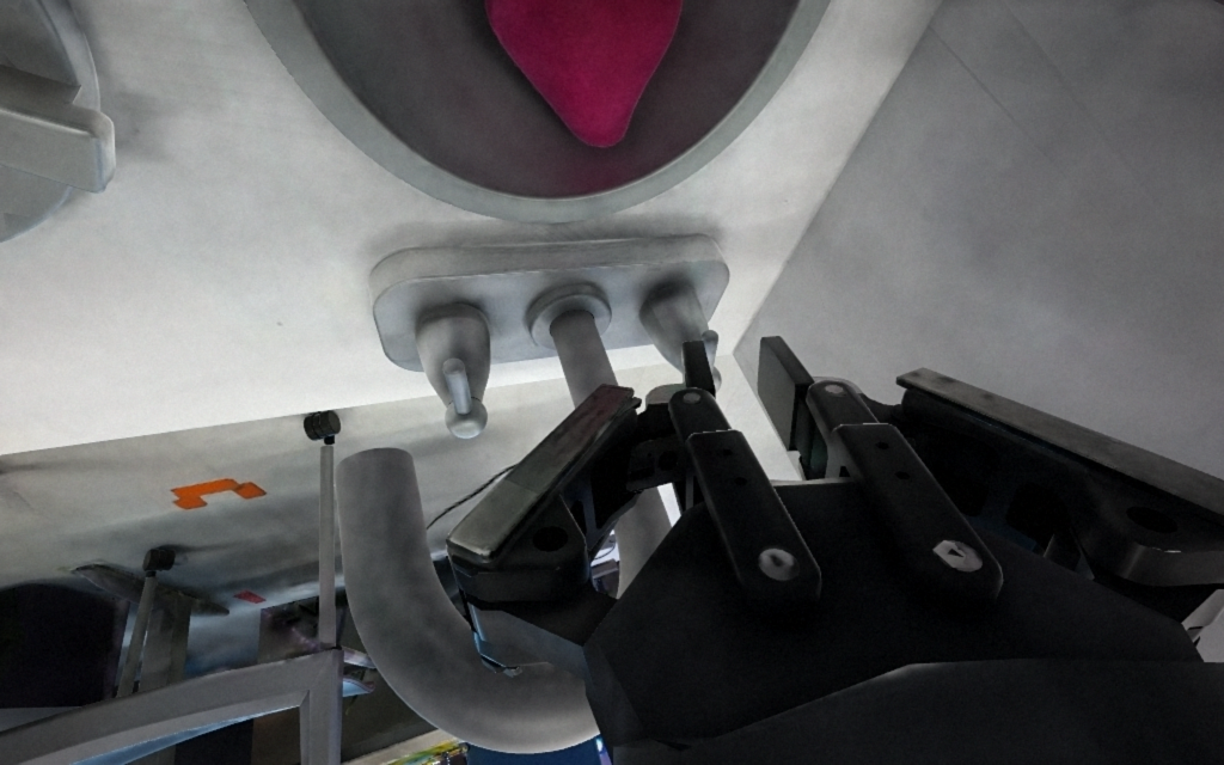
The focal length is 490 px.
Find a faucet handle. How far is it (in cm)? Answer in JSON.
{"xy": [454, 352], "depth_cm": 18.5}
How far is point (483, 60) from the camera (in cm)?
18.4
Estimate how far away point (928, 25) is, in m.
0.176
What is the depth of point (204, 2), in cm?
11.7
